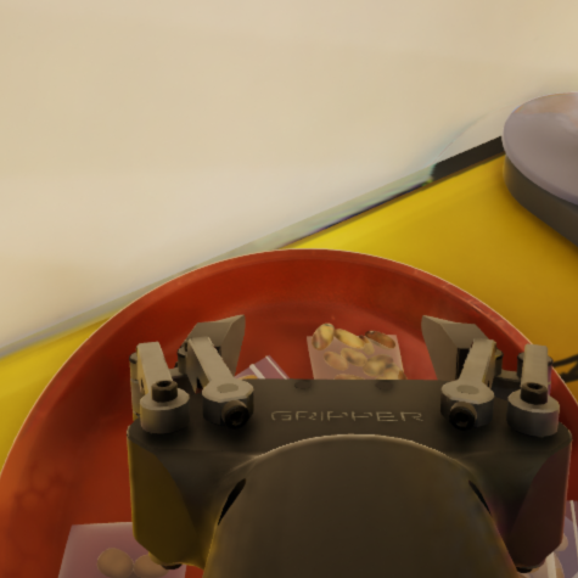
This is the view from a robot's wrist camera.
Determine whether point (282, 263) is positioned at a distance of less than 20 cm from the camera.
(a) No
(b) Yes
a

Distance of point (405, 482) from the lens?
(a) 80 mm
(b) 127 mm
a

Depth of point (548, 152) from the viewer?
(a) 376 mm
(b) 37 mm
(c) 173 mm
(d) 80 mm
a

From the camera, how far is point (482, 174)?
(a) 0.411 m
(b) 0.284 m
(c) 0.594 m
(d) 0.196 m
a

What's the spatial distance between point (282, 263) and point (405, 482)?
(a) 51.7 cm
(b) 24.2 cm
b

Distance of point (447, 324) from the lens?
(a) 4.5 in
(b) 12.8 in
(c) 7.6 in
c

